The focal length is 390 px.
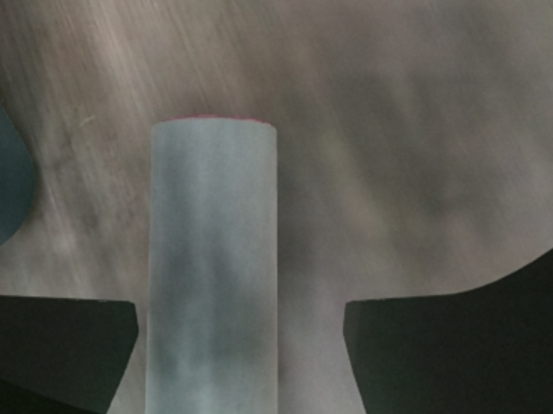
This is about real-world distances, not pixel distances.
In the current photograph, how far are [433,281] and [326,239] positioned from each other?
0.133ft

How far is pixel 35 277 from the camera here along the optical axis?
6.54 inches

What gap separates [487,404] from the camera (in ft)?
0.167

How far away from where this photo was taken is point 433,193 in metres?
0.148

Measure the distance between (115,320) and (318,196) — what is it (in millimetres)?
84

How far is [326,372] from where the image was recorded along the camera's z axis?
153 millimetres

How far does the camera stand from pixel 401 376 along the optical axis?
0.253 feet

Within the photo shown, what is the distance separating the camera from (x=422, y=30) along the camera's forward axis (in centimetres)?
14.8

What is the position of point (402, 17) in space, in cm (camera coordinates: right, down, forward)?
(4.9, -7.4, 14.8)

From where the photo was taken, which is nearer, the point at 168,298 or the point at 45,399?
the point at 45,399

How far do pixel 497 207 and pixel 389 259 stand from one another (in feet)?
0.140

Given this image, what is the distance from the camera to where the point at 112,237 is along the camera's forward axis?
0.162 m

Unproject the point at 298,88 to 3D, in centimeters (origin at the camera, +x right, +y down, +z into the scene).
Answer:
(0.9, -4.8, 15.3)

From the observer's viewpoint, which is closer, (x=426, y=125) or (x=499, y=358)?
(x=499, y=358)

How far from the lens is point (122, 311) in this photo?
104mm

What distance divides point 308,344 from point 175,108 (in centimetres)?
10.7
